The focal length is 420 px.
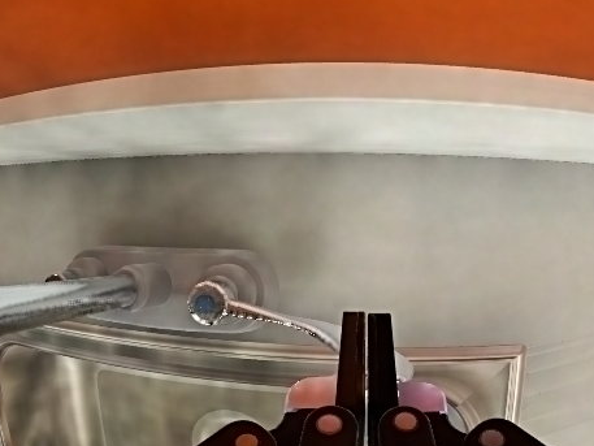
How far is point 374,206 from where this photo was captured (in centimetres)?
26.2

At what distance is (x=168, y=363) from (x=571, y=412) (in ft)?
0.952

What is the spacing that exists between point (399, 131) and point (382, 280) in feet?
0.320

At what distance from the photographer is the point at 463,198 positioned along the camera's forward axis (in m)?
0.253

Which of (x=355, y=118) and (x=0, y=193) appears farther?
(x=0, y=193)

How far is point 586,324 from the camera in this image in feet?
0.768

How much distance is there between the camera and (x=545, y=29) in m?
0.115

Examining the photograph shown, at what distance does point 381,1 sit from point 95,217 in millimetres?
259

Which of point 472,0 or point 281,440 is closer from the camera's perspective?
point 281,440

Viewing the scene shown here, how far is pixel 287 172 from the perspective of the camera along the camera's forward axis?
0.272 meters

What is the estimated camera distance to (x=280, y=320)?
20.4cm

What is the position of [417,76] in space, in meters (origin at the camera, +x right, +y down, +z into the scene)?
(0.049, -0.061, 0.161)

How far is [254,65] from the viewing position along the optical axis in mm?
172

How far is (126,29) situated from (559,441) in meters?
0.353

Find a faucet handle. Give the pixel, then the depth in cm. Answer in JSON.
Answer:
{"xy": [217, 306], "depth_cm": 20.8}

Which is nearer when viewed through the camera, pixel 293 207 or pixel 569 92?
pixel 569 92

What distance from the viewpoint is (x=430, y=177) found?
10.11 inches

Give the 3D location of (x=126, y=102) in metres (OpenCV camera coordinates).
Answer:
(-0.081, -0.056, 0.181)

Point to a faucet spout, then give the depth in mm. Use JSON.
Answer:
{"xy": [42, 304], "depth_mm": 144}
